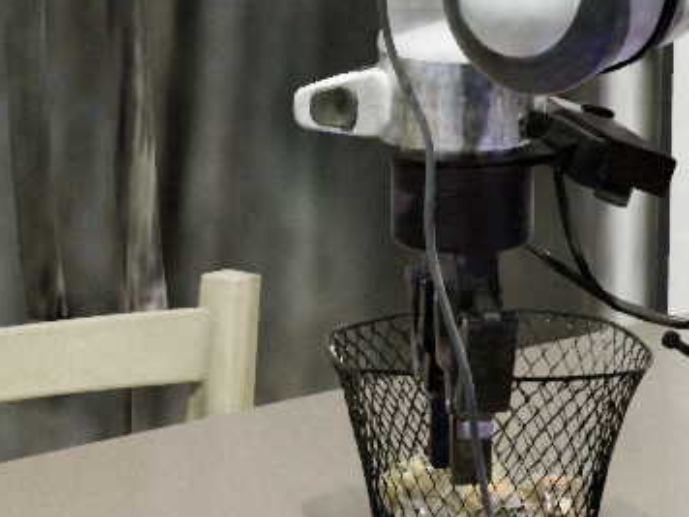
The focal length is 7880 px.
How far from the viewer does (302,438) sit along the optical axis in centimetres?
458.8

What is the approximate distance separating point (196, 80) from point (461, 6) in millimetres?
1259

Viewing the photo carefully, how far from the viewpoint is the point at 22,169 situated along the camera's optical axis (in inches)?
208.00

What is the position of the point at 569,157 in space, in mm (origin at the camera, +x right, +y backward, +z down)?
(118, -4118, -53)

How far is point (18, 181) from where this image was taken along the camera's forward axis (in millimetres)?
5289

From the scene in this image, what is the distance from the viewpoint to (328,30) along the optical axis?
5146mm

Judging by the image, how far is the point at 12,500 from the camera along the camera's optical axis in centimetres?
441.8

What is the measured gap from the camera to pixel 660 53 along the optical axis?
5.053 meters

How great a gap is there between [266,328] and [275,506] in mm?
810

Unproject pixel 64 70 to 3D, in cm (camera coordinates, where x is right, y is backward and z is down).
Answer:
(-18.9, -531.3, -12.7)

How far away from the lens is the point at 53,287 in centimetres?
530.3

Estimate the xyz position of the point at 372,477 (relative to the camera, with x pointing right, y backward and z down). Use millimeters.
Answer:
(16, -4376, 121)

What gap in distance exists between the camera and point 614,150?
4094mm

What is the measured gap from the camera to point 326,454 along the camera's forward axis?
4547mm
